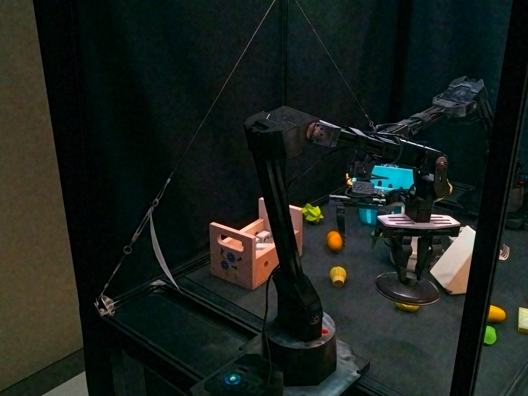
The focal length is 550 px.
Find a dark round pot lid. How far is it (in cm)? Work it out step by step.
Pixel: (402, 293)
Edge pixels: (374, 280), (440, 296)
Span in pixels = √((440 - 374)² + (296 - 280)²) = 68 px
True span ≈ 12.3 cm
Distance from the camera = focal length · true span / span in pixels = 550 · 12.3 / 68 = 99.5 cm
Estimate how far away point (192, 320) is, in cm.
112.7
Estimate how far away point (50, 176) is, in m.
1.82
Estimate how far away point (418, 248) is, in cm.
103.0
